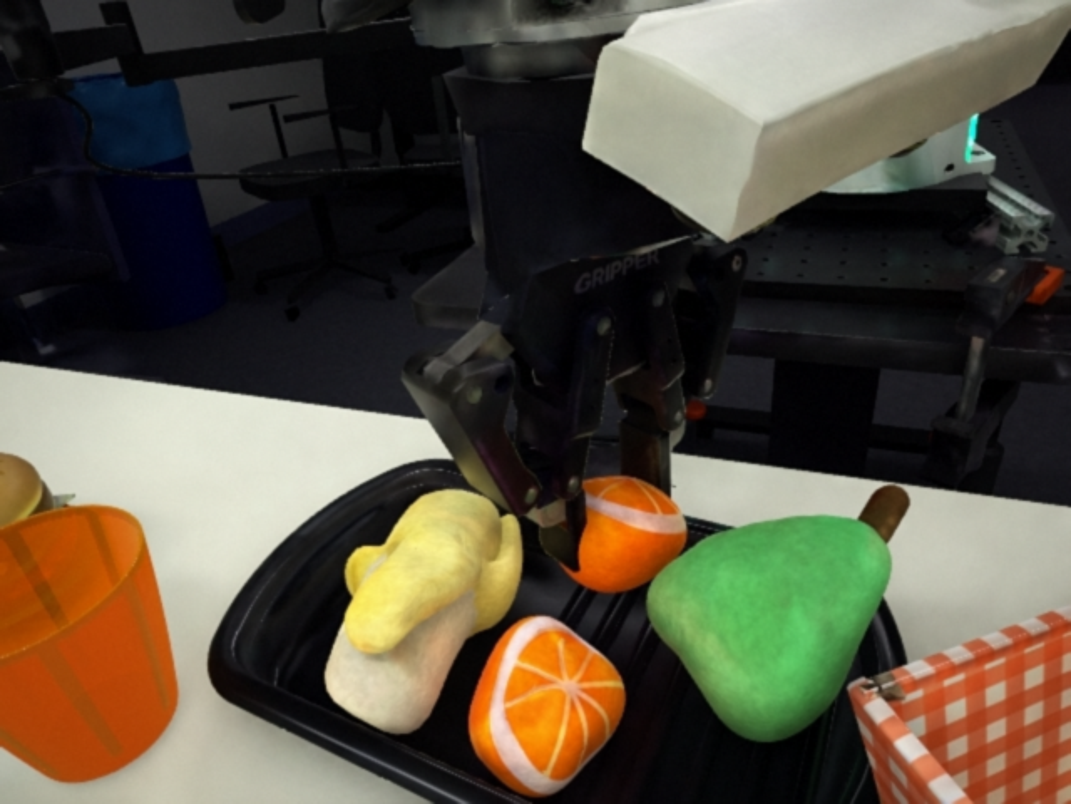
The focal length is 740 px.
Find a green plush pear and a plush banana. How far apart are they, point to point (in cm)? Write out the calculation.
Green plush pear: at (812, 597), depth ≈ 22.4 cm
Plush banana: at (384, 635), depth ≈ 22.9 cm
Difference across the image ≈ 13.2 cm
Depth difference = 22.9 - 22.4 = 0.5 cm
Distance = √(difference across the image² + depth difference²) = √(13.2² + 0.5²) = 13.2 cm
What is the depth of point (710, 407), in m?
1.751
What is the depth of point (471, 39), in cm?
17.3
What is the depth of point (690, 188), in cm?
12.3
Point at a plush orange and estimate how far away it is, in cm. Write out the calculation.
Position in the image: (628, 558)
Edges: (613, 592), (642, 480)
Size in pixels = √((642 - 613)² + (592 - 480)²) = 116 px
Real size ≈ 4.4 cm
Depth = focal length · real size / size in pixels = 740 · 4.4 / 116 = 28.1 cm
